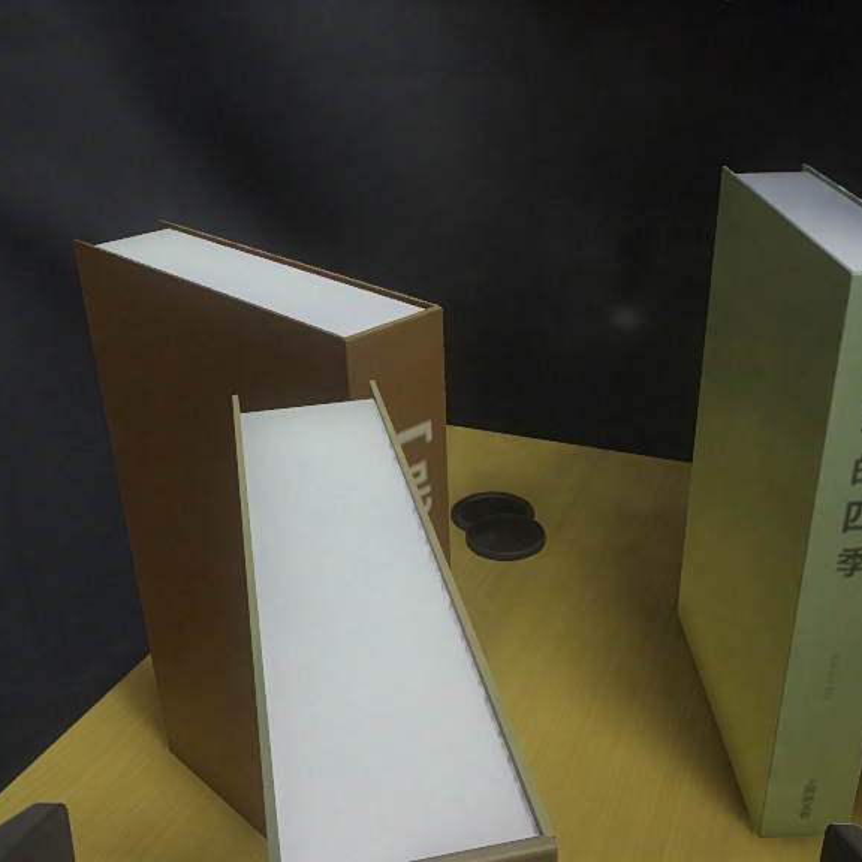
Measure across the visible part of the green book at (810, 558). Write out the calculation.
Physical size ≈ 28.7 cm
Endpoints: (783, 837), (848, 191)
Size in the image = √((848 - 783)² + (837 - 191)²) = 649 px
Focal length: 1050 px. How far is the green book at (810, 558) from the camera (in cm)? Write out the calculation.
Distance from the camera = focal length · physical size / size in the image = 1050 · 28.7 / 649 = 46.4 cm
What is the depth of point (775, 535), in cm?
44.6
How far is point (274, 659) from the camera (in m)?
0.18
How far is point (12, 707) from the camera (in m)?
1.12
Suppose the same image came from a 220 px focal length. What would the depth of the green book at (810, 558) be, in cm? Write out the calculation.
Distance from the camera = focal length · physical size / size in the image = 220 · 28.7 / 649 = 9.7 cm
